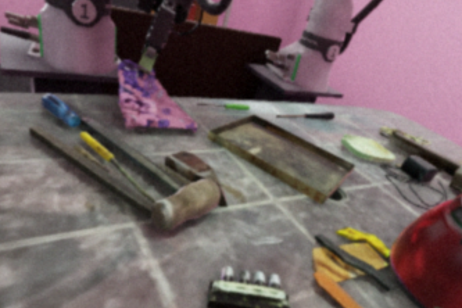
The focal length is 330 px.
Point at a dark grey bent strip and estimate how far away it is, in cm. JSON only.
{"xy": [343, 255], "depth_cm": 38.2}
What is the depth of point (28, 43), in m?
0.717
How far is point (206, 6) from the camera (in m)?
0.566
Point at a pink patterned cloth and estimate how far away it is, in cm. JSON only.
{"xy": [143, 95], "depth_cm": 55.3}
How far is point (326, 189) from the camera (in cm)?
52.4
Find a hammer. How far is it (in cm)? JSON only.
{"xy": [200, 200], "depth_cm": 37.0}
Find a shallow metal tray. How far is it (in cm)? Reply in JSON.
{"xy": [282, 153], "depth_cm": 59.3}
